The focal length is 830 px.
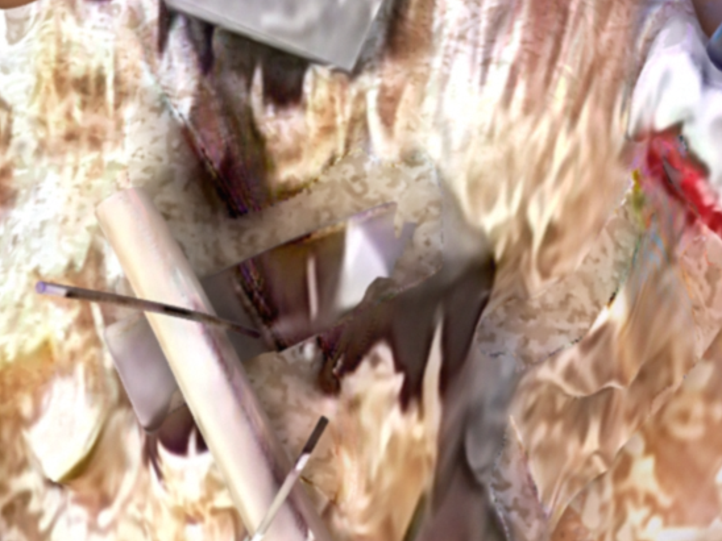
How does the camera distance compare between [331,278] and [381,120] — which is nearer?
[331,278]

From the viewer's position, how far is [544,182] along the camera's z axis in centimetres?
38.6

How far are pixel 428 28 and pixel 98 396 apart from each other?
249 millimetres

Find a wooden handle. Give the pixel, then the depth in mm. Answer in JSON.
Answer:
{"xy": [164, 270], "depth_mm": 355}

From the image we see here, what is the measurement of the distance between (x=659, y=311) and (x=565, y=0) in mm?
166

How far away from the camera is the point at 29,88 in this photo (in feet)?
1.371

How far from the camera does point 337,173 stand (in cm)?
40.8

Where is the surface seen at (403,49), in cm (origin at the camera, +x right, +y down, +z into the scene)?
(2.2, -11.4, 42.6)

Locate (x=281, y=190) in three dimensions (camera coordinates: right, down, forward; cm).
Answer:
(-3.8, -3.9, 39.8)

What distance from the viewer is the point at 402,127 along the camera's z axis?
1.335 ft

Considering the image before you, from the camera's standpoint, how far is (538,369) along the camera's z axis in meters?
0.377

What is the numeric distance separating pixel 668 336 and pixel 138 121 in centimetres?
28.5

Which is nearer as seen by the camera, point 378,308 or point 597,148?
point 378,308

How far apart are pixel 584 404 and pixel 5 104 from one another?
0.322 meters

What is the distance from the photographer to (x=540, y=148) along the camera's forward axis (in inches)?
15.28

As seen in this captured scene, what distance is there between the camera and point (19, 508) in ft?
1.203

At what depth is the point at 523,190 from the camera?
38.0 cm

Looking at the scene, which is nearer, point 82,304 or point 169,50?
point 82,304
